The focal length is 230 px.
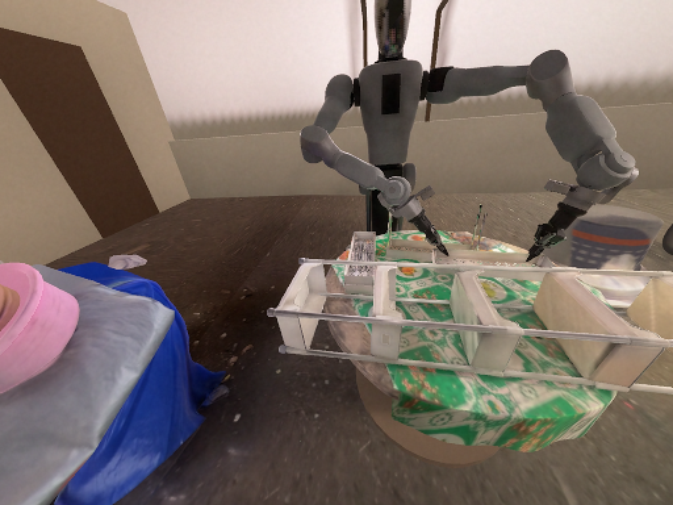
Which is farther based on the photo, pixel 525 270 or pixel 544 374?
pixel 525 270

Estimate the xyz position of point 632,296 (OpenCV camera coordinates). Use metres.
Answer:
(1.594, 0.237, 1.246)

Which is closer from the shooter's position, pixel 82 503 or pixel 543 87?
pixel 82 503

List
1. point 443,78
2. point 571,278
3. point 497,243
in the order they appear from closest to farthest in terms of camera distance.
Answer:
point 571,278, point 443,78, point 497,243

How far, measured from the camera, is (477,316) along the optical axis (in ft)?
1.63

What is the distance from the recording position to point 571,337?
0.43 meters

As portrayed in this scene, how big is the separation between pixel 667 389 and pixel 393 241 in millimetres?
771

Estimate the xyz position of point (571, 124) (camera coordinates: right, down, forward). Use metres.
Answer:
(0.656, -0.359, 0.648)

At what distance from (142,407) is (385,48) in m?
1.40

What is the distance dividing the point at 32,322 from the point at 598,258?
2128 mm

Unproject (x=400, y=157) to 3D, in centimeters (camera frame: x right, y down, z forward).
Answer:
(28.2, -42.1, 102.5)

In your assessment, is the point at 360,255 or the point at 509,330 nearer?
the point at 509,330

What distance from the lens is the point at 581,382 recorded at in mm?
481

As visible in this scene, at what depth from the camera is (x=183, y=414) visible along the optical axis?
79.2 cm

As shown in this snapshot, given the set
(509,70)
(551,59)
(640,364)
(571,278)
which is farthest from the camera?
(509,70)

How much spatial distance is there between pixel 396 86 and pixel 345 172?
433mm

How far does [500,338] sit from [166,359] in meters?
0.90

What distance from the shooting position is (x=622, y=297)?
4.100 feet

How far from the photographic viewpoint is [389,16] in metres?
0.80

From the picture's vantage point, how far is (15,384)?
42.9 centimetres

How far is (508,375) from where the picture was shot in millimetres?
506

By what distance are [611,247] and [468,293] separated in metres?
1.27

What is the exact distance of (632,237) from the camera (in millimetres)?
1138
